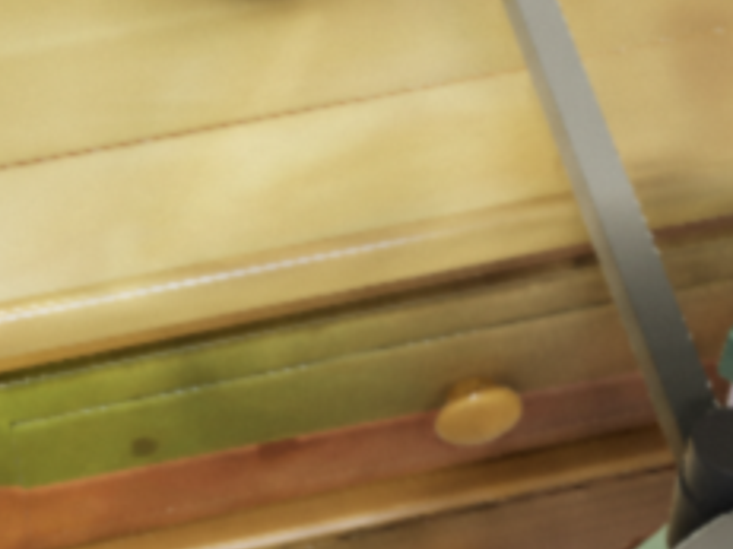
1. Give me the depth of the point at column 575, row 429.
Approx. 1311 millimeters.
2. Find the distance between the wooden drawer near column 287, row 391 and the camera.
Approx. 1206 millimeters.
3. How far is the point at column 147, row 312 from where the picture was taken?
Approx. 1065 millimeters.
4. Give the 3D distance separating the point at column 588, row 39 and the wooden drawer near column 287, row 391.
Approx. 236 millimeters.
5. Need depth of the point at column 588, row 39 from the camera.
Approx. 1148 millimeters.
6. Under 660 millimeters from the camera, the point at column 433, row 52? (yes/no)
No.
